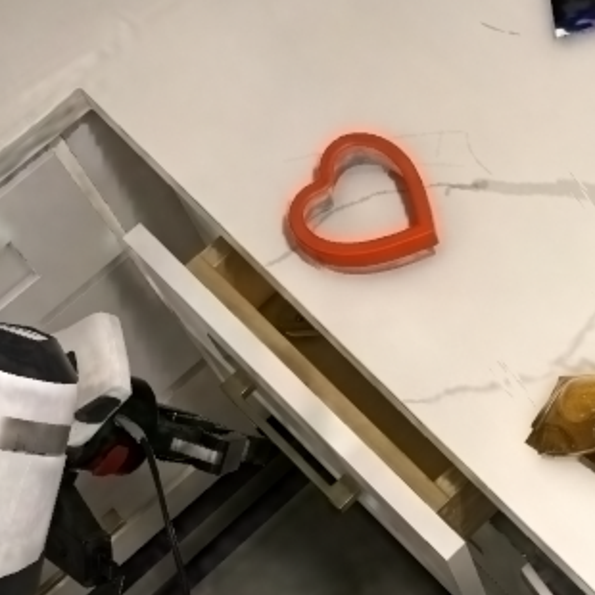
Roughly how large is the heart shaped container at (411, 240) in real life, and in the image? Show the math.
Real span ~ 10.0 cm
Opposite edges: (340, 136), (374, 272)
Span in the image = sqrt((374 - 340)**2 + (272 - 136)**2) = 140 px
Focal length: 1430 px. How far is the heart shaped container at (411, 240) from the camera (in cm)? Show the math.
Depth = focal length * real span / span in the image = 1430 * 10.0 / 140 = 102.1 cm
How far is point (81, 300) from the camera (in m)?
1.329
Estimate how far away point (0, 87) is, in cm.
111.2
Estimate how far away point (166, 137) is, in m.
1.081
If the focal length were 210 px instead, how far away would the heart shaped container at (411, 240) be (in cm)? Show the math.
Depth = focal length * real span / span in the image = 210 * 10.0 / 140 = 15.0 cm
